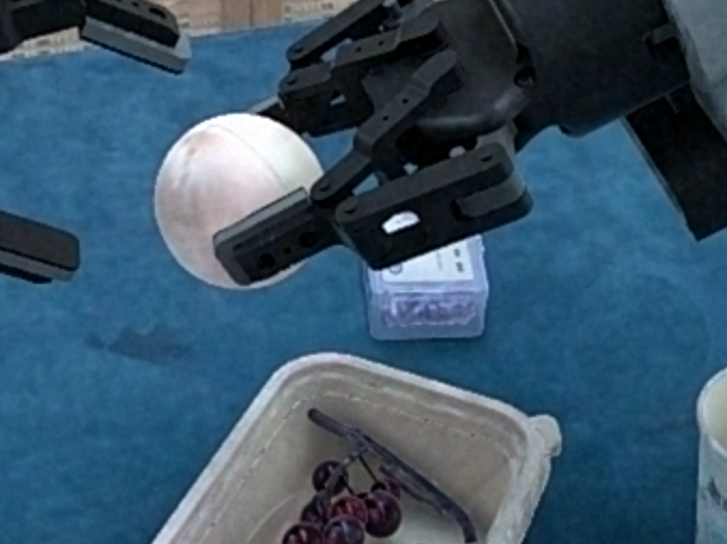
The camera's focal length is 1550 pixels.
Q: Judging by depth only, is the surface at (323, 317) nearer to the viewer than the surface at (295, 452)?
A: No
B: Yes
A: A: No
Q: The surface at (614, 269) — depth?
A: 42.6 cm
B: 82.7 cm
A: B: 82.7 cm
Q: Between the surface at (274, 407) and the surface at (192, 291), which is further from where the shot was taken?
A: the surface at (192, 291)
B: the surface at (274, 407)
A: A: the surface at (192, 291)
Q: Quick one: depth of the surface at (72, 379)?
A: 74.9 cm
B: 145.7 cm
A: A: 74.9 cm
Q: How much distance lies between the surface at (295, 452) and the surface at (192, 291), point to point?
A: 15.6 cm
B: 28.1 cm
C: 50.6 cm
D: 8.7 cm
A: A: 15.6 cm
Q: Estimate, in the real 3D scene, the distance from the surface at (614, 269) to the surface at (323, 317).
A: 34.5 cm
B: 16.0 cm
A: B: 16.0 cm
